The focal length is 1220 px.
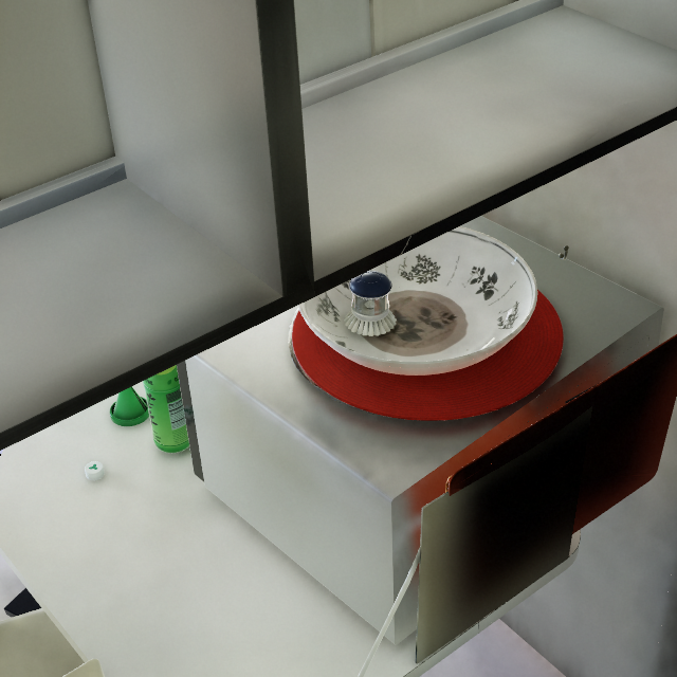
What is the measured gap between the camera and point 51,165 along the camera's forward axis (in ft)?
4.18

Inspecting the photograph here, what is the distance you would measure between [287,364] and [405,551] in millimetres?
313

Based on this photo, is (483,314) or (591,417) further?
(483,314)

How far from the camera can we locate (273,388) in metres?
1.65

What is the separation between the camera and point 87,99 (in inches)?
49.70

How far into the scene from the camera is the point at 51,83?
48.32 inches

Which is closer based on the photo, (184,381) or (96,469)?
(184,381)

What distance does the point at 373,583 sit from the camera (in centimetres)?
161.0

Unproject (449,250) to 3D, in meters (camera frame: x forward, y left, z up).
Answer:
(1.796, -0.163, 0.130)

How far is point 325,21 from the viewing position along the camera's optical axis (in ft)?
4.66

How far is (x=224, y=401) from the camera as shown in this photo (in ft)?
5.59

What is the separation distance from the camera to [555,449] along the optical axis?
1.59 meters

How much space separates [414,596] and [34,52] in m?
0.85

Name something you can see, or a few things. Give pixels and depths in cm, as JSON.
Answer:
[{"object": "grey board", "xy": [460, 579], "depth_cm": 160.8}]

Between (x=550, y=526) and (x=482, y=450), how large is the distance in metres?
0.20

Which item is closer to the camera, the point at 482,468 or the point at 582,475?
the point at 482,468

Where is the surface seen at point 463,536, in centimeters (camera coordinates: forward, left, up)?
(155.6, -16.0, -25.3)

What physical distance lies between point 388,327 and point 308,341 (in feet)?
0.37
